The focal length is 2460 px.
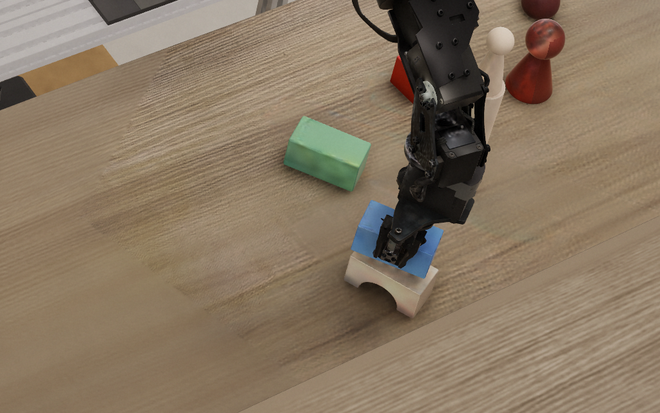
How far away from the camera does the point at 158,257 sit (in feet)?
5.930

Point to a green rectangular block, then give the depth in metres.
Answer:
(310, 145), 1.863 metres

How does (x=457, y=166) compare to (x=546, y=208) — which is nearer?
(x=457, y=166)

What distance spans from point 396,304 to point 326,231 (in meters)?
0.082

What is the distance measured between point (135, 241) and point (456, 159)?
0.279 meters

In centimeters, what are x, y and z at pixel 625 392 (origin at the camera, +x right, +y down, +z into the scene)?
(19.7, 12.3, 163.4)

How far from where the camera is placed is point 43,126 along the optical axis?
6.129ft

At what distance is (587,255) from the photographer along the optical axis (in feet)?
5.590

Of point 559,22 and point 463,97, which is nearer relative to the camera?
point 463,97

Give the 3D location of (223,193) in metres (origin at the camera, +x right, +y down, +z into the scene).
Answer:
(-0.080, -0.009, 1.857)

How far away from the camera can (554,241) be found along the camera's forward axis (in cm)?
188.4

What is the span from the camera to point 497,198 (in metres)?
1.902

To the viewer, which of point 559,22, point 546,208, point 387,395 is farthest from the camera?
point 559,22

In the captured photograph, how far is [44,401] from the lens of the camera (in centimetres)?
170.9

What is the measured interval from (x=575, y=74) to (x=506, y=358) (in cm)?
43.1

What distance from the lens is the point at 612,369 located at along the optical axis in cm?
164.4

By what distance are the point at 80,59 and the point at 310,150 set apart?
0.847 meters

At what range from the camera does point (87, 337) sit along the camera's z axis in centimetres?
175.0
